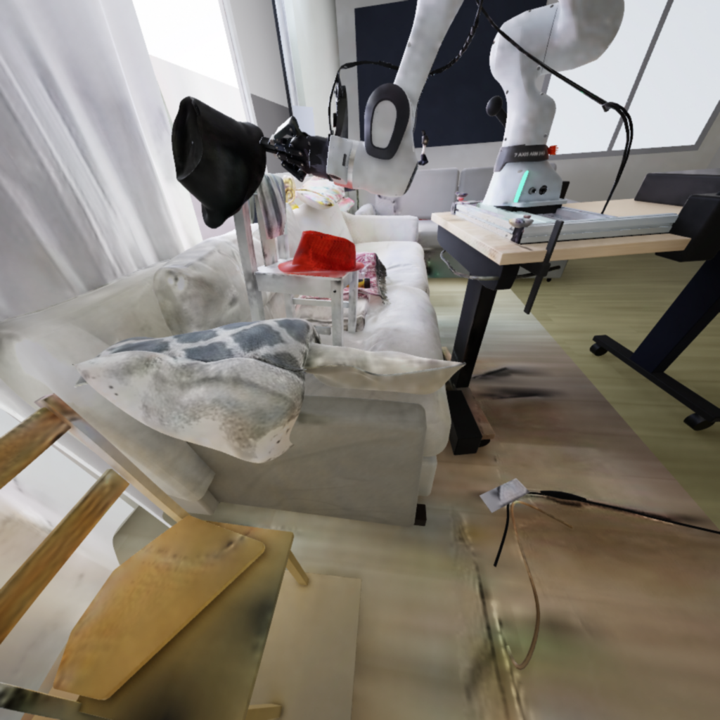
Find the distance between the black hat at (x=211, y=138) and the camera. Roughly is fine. Roughly 50cm.
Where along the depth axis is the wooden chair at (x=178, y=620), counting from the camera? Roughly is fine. The camera is 45cm from the wooden chair at (x=178, y=620).
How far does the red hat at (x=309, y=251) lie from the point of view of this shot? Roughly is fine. 70cm, roughly.
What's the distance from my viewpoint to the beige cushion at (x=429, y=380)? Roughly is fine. I'd estimate 45cm.
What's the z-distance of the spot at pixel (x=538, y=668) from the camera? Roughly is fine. About 62cm.
